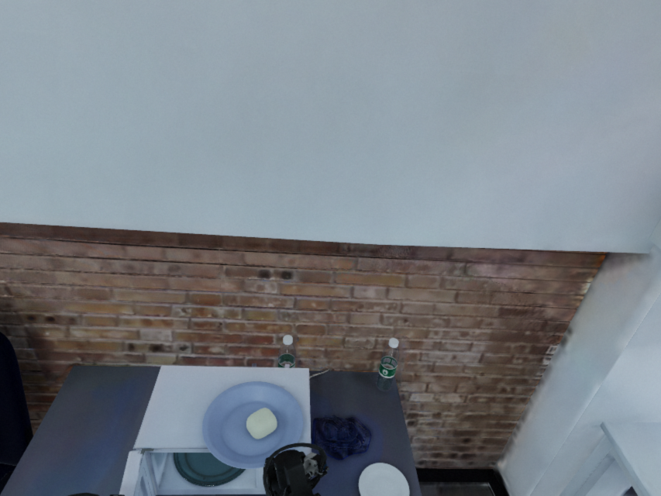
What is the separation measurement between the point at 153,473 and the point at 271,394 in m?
0.38

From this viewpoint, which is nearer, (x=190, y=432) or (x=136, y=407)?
(x=190, y=432)

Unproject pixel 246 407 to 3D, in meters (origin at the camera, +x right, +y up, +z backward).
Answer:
(-0.239, -0.456, -1.244)

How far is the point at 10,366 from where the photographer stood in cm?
139.8

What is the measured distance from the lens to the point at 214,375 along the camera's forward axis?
1.33 m

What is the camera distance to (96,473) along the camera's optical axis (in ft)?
4.30

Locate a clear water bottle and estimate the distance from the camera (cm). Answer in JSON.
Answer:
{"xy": [387, 380], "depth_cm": 162.5}

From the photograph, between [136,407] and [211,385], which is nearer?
[211,385]

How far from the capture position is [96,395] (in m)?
1.53

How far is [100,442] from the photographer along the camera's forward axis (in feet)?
4.56

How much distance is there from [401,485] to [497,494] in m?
1.09

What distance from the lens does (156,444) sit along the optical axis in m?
1.13

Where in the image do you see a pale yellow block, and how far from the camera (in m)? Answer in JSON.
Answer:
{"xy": [258, 429], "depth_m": 1.153}

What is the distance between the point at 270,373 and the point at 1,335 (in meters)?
0.88

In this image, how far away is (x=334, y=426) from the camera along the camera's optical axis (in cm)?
148.4

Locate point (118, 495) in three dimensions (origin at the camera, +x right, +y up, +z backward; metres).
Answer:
(-0.445, -0.520, -0.912)

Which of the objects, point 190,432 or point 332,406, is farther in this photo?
point 332,406

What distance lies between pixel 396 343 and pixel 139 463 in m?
0.87

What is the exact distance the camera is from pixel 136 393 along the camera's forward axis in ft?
5.10

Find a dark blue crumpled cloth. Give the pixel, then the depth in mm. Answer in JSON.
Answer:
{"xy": [335, 442], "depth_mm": 1457}
